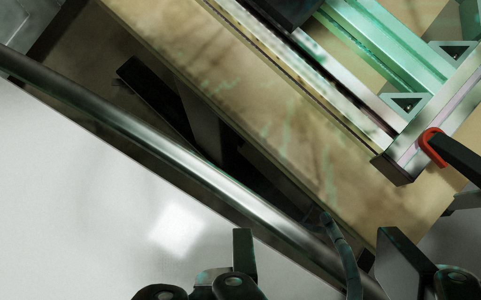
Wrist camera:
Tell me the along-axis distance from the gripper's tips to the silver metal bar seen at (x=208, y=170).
16.1 centimeters
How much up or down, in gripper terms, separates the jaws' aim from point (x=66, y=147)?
Up: 2.5 centimeters
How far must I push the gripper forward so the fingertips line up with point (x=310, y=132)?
27.4 centimeters
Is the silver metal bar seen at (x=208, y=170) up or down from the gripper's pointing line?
Down
